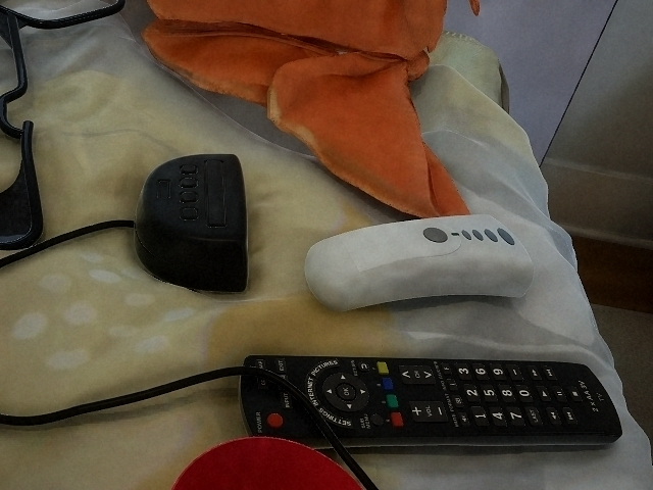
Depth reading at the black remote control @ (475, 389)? 40.0cm
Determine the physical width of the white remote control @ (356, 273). 4.8cm
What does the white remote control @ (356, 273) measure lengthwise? 13.6cm
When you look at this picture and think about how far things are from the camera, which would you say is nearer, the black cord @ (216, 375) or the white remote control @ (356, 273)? the black cord
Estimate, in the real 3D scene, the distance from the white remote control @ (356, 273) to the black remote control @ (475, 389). 9.0cm
